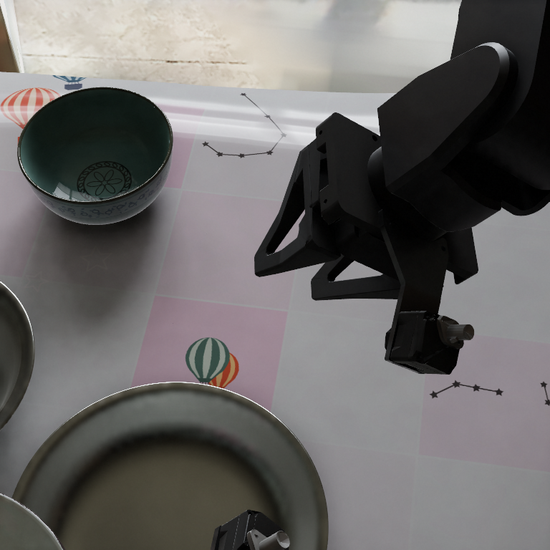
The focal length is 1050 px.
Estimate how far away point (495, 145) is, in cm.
48.3
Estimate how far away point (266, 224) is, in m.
0.775
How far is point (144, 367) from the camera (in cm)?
70.8
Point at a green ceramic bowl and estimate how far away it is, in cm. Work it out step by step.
Location: (87, 160)
Edges: (17, 155), (172, 155)
Size in the image = 172 - 17 = 155 px
True size: about 11.1 cm
Distance = focal length * true size / size in the image = 1050 * 11.1 / 155 = 75.2 cm
